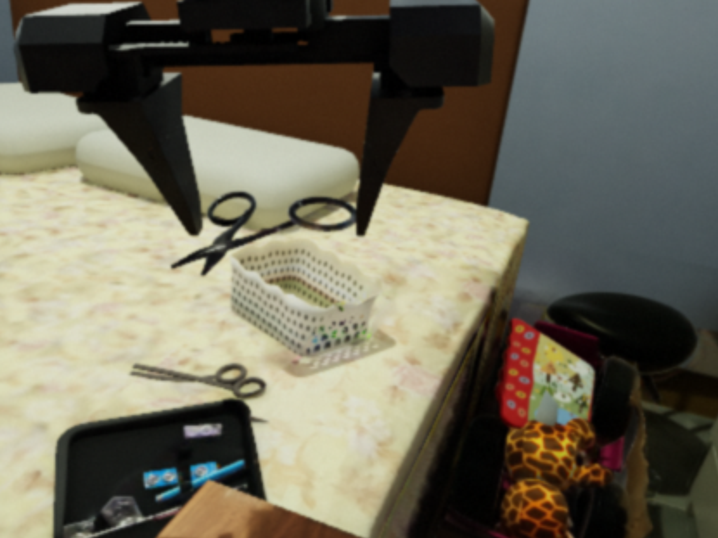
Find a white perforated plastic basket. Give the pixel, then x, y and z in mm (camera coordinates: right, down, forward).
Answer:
[294,281], at (-95, 19, 976)

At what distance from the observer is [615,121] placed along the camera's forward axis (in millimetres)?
1819

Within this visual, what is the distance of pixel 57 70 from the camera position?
26.0 centimetres

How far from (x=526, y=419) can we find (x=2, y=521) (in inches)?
33.31

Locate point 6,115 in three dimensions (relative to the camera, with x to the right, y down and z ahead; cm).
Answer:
(-76.1, -33.0, 142.7)

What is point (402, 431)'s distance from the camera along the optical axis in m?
0.72

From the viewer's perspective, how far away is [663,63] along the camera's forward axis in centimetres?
173.7

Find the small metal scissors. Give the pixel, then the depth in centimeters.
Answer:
(222,244), 29.4 centimeters

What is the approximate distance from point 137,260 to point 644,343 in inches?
44.83

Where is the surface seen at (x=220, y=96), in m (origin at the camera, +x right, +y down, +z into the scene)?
(-0.360, -0.446, 1.740)

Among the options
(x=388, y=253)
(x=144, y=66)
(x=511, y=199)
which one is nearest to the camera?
(x=144, y=66)

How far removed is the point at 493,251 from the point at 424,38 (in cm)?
108.8

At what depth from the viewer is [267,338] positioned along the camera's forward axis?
859 mm

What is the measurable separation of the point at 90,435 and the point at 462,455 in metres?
0.69

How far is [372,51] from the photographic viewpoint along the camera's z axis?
278mm

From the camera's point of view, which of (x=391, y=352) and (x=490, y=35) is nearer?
(x=490, y=35)

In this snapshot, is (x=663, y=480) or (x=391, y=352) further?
(x=663, y=480)

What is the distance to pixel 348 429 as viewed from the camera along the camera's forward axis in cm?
70.8

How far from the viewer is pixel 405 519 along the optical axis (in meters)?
0.75
